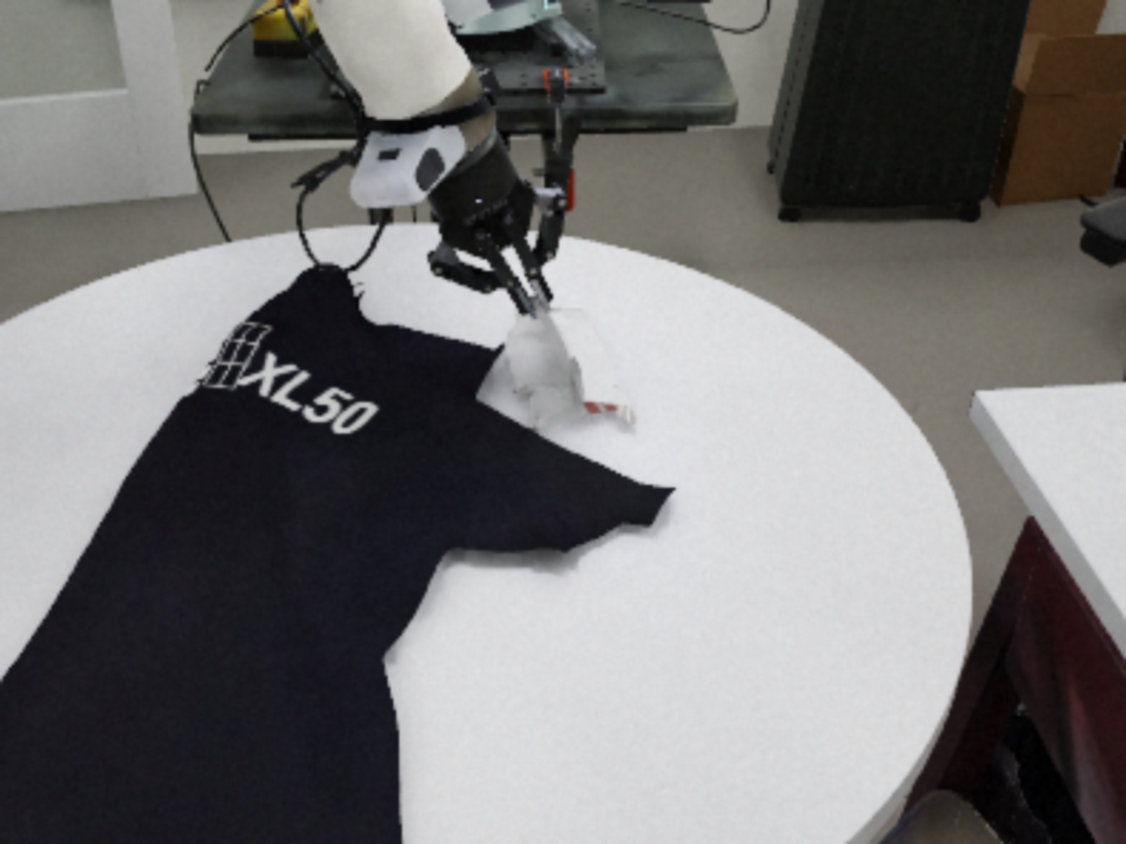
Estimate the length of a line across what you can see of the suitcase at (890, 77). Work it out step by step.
Real span ≈ 49.4 cm
Endpoints: (787, 55), (1008, 103)
Apparent span = √((1008 - 787)² + (103 - 55)²) = 226 px
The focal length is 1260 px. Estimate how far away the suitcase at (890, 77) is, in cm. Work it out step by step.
Distance from the camera = focal length × real span / apparent span = 1260 × 49.4 / 226 = 275.4 cm
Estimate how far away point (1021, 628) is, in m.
0.999
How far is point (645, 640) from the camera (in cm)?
84.7
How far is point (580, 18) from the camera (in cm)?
157.4
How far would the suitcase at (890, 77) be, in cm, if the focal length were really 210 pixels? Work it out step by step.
Distance from the camera = focal length × real span / apparent span = 210 × 49.4 / 226 = 45.9 cm
